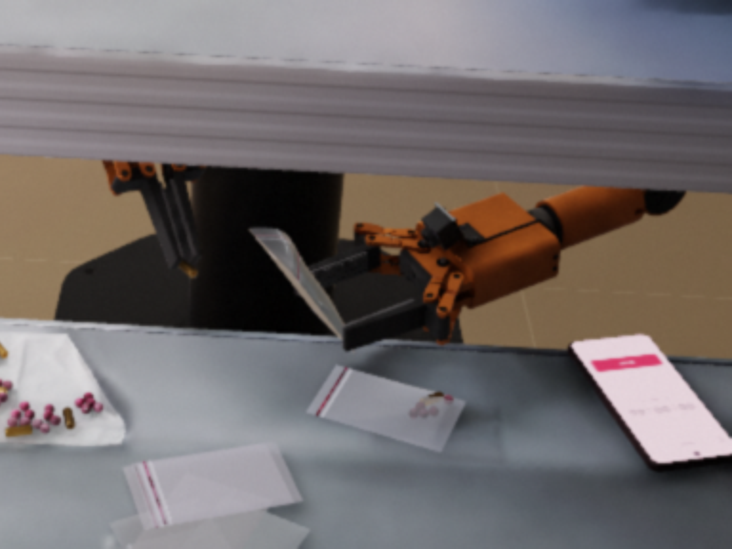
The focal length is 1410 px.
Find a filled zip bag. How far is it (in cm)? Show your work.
Location: (345, 386)
Edges: (322, 387), (453, 425)
Size in the image = sqrt((453 - 322)^2 + (425 - 387)^2) = 136 px
True size: about 10.8 cm
Depth = focal length * true size / size in the image = 1410 * 10.8 / 136 = 112.0 cm
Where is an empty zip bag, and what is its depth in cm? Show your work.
Location: (214, 475)
Edges: (143, 494), (287, 470)
Size in the image = sqrt((287 - 143)^2 + (494 - 470)^2) = 146 px
True size: about 10.6 cm
Depth = focal length * true size / size in the image = 1410 * 10.6 / 146 = 102.4 cm
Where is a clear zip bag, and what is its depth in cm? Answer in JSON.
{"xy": [269, 237], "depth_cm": 105.4}
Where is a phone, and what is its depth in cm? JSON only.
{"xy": [626, 366], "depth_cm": 113.1}
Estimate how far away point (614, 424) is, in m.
1.084
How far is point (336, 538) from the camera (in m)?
0.967
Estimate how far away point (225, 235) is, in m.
1.409
